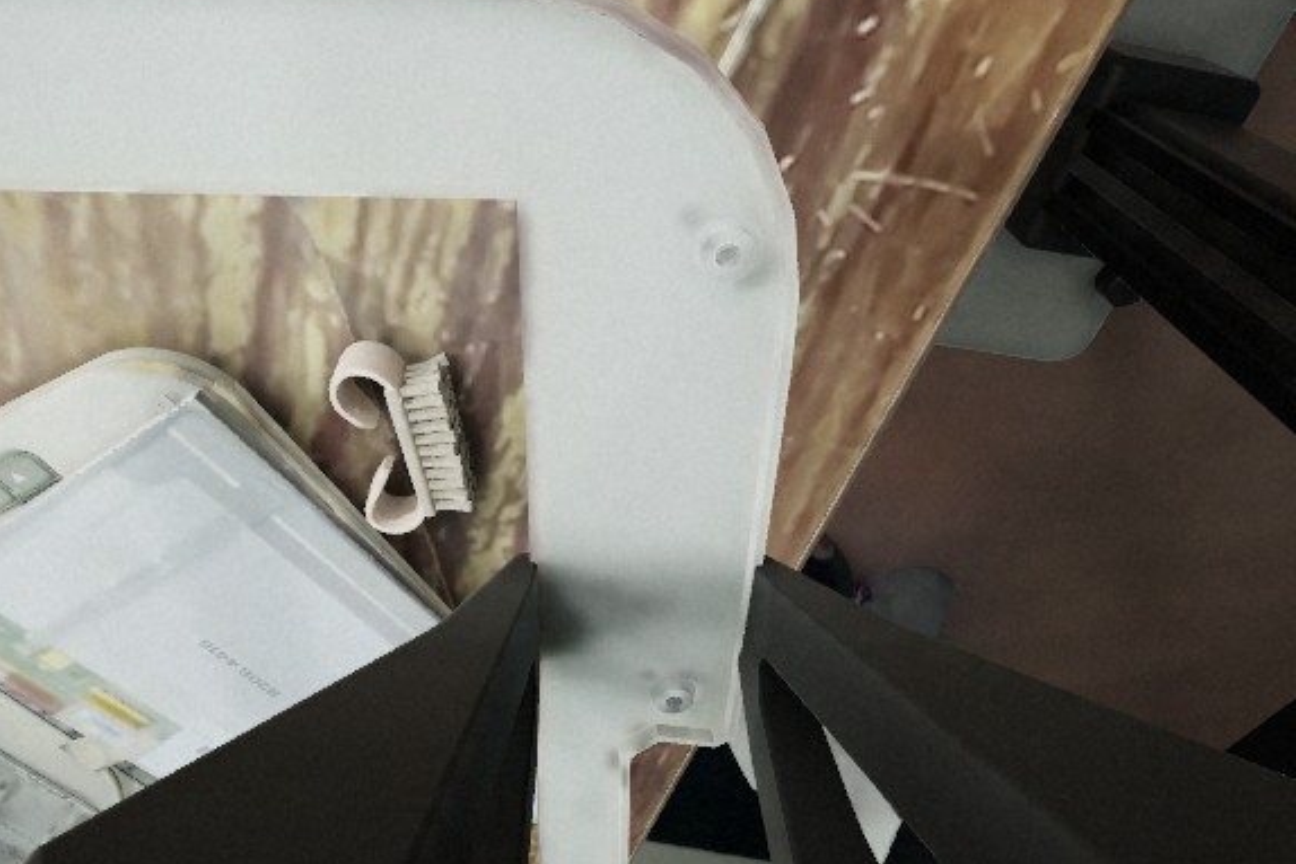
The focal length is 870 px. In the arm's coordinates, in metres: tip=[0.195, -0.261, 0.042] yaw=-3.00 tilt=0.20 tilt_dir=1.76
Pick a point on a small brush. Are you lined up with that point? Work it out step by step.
Small brush: pixel (416, 393)
Where the gripper would land: (601, 197)
Gap right in the picture ≈ -0.052 m
Gap up in the picture ≈ -0.050 m
Picture right, in the arm's axes = (cos(yaw), sin(yaw)) = (cos(-3.00), sin(-3.00)) = (-0.990, -0.141)
Picture up, in the arm's axes = (-sin(yaw), cos(yaw)) = (0.141, -0.990)
Move = gap right × picture right + gap up × picture up = -0.052 × (-0.990, -0.141) + (-0.050) × (0.141, -0.990) = (0.044, 0.057) m
Target = tip + move = (0.195, -0.261) + (0.044, 0.057) = (0.239, -0.204) m
Distance to move = √(0.044² + 0.057²) = 0.072 m
Lined up (within 0.02 m)? 0.072 ≥ 0.02, so no
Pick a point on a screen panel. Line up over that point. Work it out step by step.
Screen panel: pixel (107, 637)
Where the gripper would land: (601, 197)
Gap right in the picture ≈ -0.166 m
Gap up in the picture ≈ -0.142 m
Picture right, in the arm's axes = (cos(yaw), sin(yaw)) = (cos(-3.00), sin(-3.00)) = (-0.990, -0.141)
Picture up, in the arm's axes = (-sin(yaw), cos(yaw)) = (0.141, -0.990)
Move = gap right × picture right + gap up × picture up = -0.166 × (-0.990, -0.141) + (-0.142) × (0.141, -0.990) = (0.144, 0.164) m
Target = tip + move = (0.195, -0.261) + (0.144, 0.164) = (0.339, -0.097) m
Distance to move = √(0.144² + 0.164²) = 0.218 m
Lined up before moving (within 0.02 m)? 0.218 ≥ 0.02, so no
